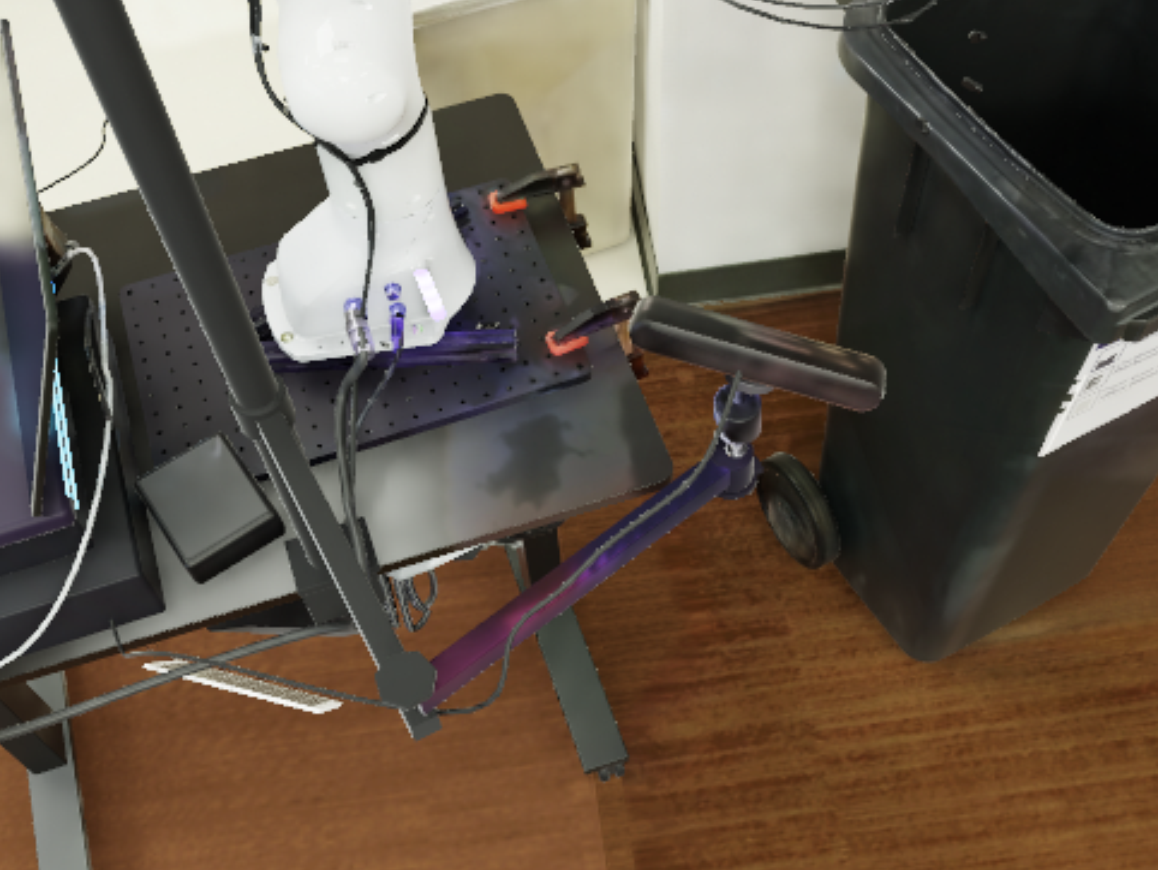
how wide the dark rectangular box at pixel (210, 513) is in metres?
I'd estimate 0.10 m.
I'm trying to tell which is farther from the camera, the dark rectangular box at pixel (210, 513) or the clamp at pixel (508, 200).
My answer is the clamp.
